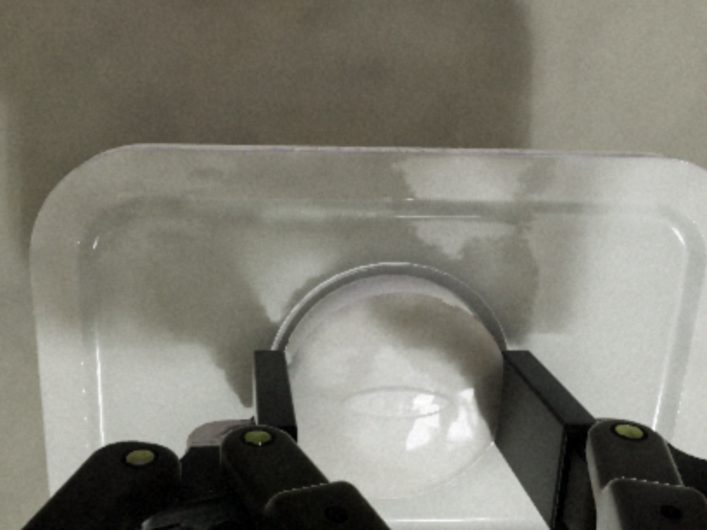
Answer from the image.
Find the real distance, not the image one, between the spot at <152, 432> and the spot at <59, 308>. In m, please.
That's roughly 0.037 metres.
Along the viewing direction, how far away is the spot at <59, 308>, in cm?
Roughly 16.0 centimetres from the viewpoint.
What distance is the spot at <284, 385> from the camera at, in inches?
About 5.7 inches from the camera.
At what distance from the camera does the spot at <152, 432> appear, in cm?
Close to 17.3 centimetres.
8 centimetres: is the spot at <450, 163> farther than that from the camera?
yes
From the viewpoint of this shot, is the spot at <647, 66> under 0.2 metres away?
no
